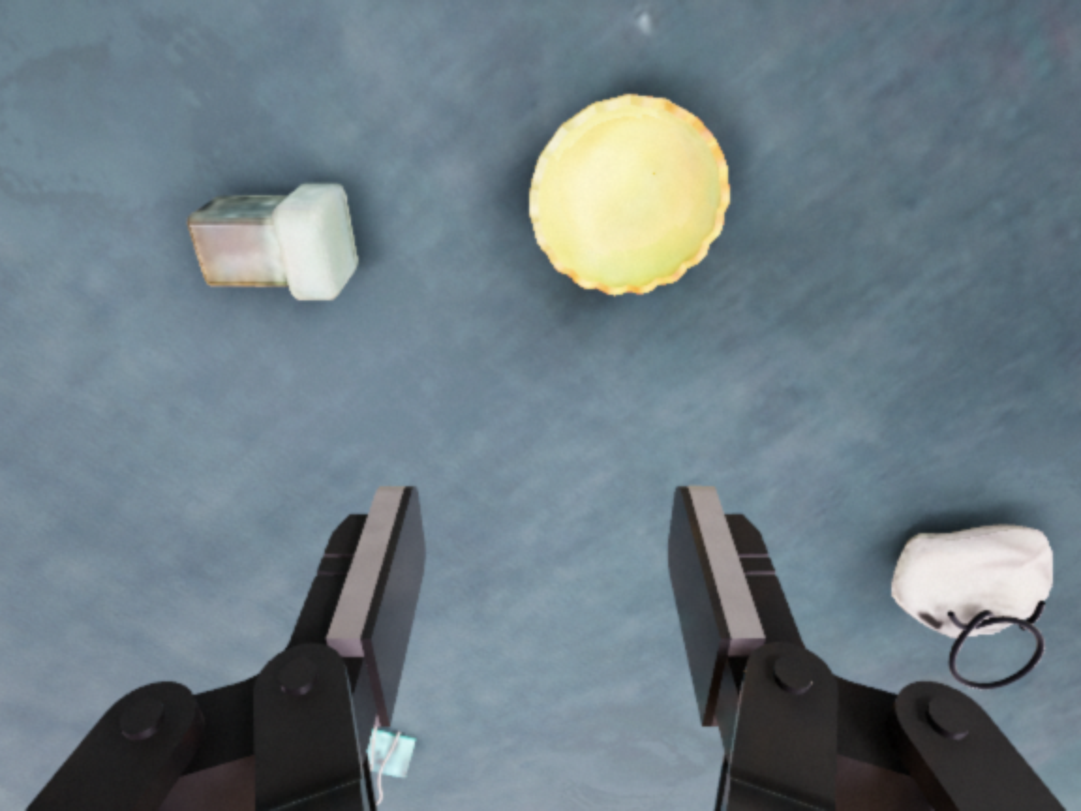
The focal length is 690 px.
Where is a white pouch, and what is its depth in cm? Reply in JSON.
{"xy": [976, 590], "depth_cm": 22.9}
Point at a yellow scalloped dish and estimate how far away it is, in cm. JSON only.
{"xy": [667, 171], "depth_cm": 16.8}
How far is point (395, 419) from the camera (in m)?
0.22
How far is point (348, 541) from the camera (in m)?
0.12
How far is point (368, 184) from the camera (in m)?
0.17
